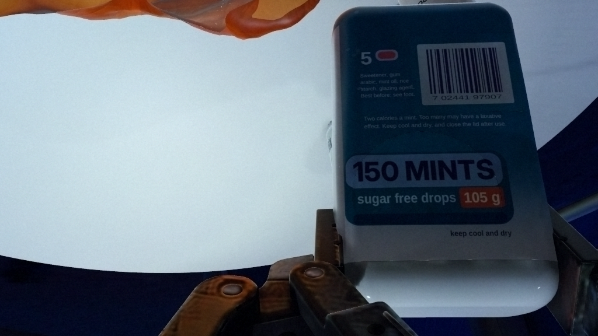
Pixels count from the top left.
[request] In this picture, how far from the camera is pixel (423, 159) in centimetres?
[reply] 14.6 centimeters
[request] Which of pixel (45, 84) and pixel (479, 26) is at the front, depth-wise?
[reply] Pixel (479, 26)
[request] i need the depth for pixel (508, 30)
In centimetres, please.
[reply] 16.2 centimeters
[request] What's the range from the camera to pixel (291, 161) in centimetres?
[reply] 61.0 centimeters
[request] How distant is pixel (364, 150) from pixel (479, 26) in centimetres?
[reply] 5.5 centimeters
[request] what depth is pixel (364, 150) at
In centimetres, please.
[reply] 14.8 centimeters
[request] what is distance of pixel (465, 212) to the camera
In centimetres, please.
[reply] 14.0 centimeters
